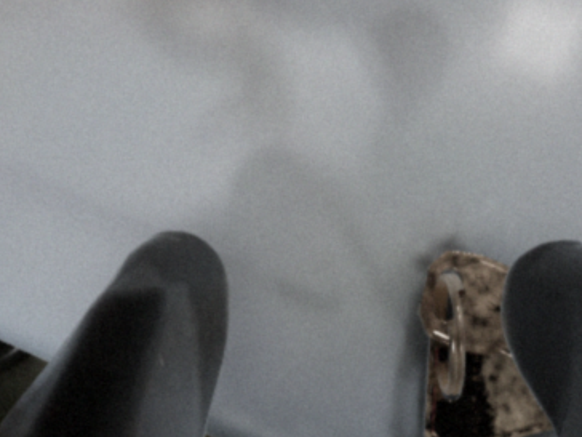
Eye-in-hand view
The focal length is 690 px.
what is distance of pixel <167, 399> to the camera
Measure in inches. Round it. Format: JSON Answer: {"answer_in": 3}
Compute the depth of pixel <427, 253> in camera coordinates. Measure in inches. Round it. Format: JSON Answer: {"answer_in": 6}
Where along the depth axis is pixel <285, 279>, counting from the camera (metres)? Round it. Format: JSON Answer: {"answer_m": 0.15}
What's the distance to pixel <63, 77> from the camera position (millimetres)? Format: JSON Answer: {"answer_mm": 164}
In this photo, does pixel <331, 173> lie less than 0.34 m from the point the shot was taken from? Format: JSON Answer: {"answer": true}
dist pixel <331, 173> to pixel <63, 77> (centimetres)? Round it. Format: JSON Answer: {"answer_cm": 7}
